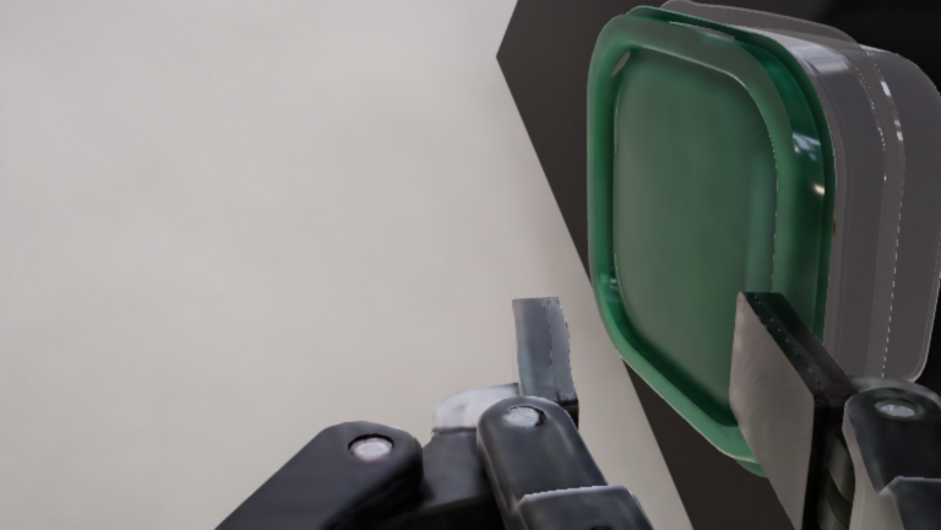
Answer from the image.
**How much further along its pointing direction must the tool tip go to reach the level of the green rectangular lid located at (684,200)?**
Something like 4.9 cm.

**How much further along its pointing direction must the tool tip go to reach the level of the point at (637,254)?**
Something like 6.9 cm.

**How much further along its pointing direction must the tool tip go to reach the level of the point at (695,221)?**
Something like 4.5 cm.

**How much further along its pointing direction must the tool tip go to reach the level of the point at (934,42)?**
Something like 4.3 cm.

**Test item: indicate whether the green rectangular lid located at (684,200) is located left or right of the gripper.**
Right, that's it.

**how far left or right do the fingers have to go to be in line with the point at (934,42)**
That's 6.0 cm right.

